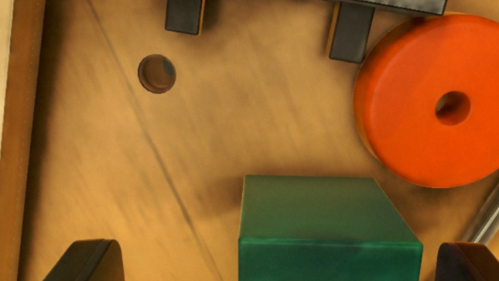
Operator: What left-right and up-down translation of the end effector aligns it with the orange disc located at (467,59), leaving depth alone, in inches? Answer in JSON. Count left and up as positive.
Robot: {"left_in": -1.5, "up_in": 1.5}
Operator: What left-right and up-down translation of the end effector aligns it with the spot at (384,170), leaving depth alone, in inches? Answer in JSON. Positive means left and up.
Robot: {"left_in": -1.0, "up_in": 0.4}
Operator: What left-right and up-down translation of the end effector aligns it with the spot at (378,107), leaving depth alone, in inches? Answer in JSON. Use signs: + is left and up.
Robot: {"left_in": -0.8, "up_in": 1.1}
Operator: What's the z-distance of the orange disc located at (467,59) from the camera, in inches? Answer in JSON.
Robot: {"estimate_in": 3.3}
